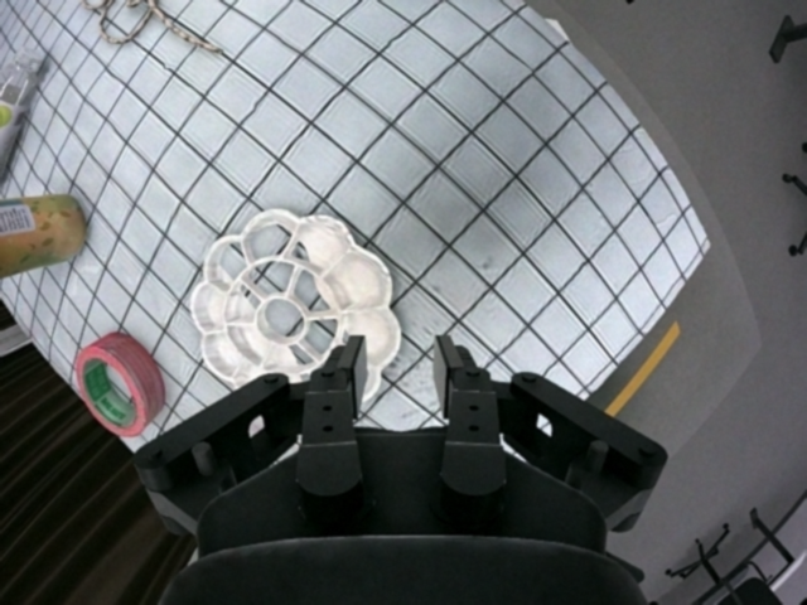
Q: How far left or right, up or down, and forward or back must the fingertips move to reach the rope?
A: left 23.3 cm, up 28.5 cm, forward 11.4 cm
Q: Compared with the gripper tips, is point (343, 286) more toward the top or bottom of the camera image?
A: top
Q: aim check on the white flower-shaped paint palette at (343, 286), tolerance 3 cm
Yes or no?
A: no
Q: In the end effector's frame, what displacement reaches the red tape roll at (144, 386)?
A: left 24.2 cm, down 8.0 cm, forward 9.5 cm
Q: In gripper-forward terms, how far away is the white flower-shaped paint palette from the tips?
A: ~12.6 cm
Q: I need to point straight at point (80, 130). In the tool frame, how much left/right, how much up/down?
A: left 33.4 cm, up 18.0 cm
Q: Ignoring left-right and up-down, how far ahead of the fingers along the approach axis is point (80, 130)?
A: ~12.5 cm
